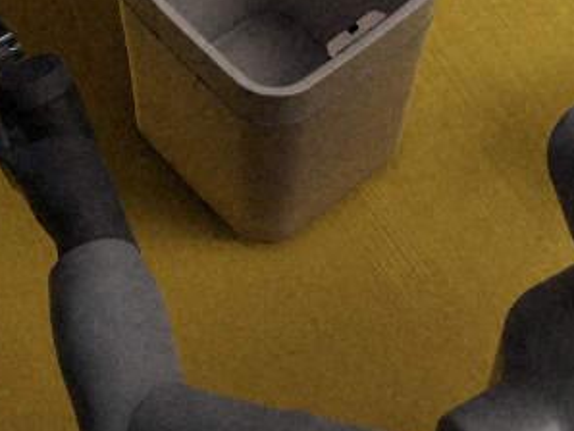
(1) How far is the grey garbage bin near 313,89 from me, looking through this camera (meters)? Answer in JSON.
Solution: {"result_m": 2.28}
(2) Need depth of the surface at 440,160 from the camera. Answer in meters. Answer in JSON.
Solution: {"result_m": 2.58}
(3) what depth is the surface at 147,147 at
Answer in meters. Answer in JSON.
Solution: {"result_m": 2.57}
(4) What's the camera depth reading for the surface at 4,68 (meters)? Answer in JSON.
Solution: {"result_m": 2.31}
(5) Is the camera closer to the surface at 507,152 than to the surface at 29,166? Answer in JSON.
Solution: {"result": false}
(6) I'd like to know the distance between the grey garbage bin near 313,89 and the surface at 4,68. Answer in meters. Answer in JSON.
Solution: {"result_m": 0.25}
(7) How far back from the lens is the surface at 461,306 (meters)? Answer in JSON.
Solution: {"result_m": 2.51}
